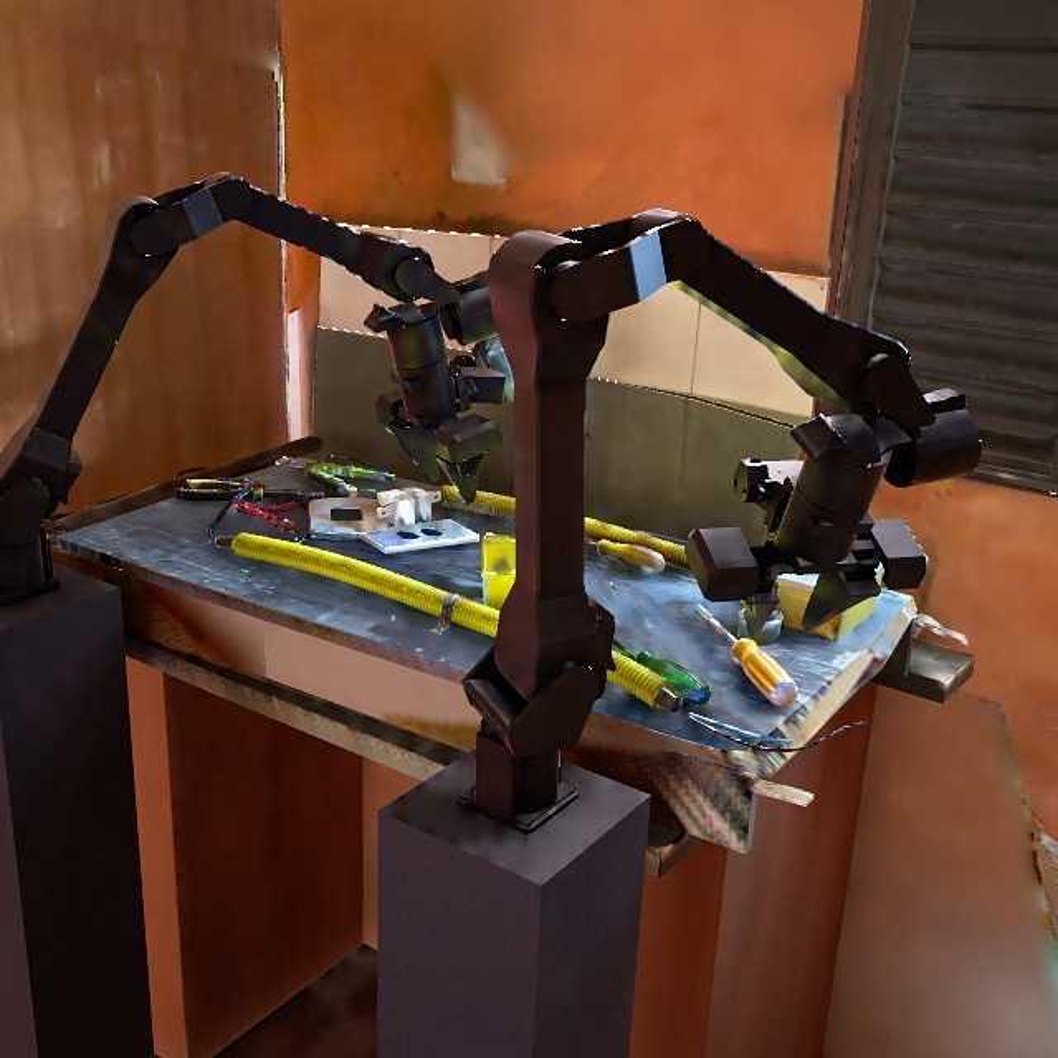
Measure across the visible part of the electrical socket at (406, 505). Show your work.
Physical size ≈ 6.2 cm
Edge pixels: (376, 505), (431, 505)
Size in the image = 431 - 376 = 55 px
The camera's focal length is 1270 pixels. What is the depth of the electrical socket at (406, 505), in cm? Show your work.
Depth = focal length · physical size / size in the image = 1270 · 6.2 / 55 = 143.2 cm
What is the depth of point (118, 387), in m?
1.83
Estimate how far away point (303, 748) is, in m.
1.92
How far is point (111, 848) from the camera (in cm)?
131.1
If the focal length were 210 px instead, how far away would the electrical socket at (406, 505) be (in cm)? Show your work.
Depth = focal length · physical size / size in the image = 210 · 6.2 / 55 = 23.7 cm
